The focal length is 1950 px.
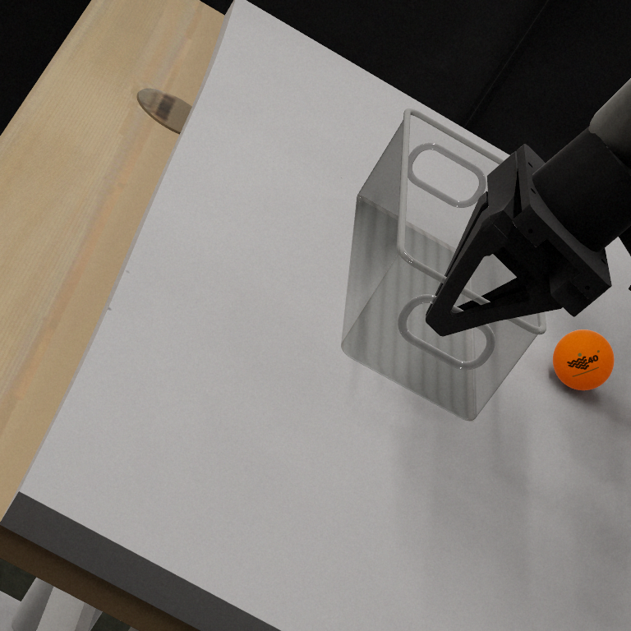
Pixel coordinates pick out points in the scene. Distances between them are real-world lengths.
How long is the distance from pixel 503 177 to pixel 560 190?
5.5cm

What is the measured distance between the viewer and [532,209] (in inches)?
40.30

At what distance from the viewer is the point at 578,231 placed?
105.1cm

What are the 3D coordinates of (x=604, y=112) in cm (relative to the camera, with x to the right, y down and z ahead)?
(15.4, -10.8, 104.0)

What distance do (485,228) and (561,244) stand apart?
48 mm

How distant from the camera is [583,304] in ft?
3.438

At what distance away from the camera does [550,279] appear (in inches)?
41.91

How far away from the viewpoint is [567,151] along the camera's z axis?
1057mm

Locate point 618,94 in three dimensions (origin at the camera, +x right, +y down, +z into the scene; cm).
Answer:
(16.0, -11.7, 103.1)

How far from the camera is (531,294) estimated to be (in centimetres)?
107.5

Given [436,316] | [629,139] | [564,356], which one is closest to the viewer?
[629,139]

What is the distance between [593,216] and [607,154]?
0.034m

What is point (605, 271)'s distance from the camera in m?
1.053

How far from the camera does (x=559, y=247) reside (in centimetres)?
103.0

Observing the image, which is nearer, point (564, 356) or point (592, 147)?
point (592, 147)

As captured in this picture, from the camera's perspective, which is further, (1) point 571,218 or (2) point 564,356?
(2) point 564,356

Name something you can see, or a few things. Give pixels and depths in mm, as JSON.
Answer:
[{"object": "orange ping pong ball", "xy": [579, 361], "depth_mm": 1278}]
